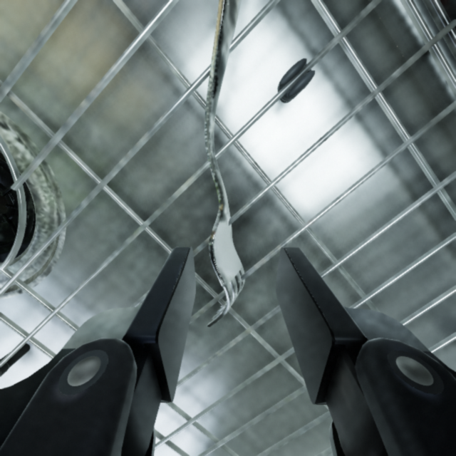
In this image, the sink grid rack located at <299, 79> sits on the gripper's right.
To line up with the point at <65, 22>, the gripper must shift left.
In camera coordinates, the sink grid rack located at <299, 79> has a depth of 3 in.
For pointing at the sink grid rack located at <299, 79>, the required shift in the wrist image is up.
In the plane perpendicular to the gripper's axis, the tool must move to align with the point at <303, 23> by 1 in right and 4 in up.
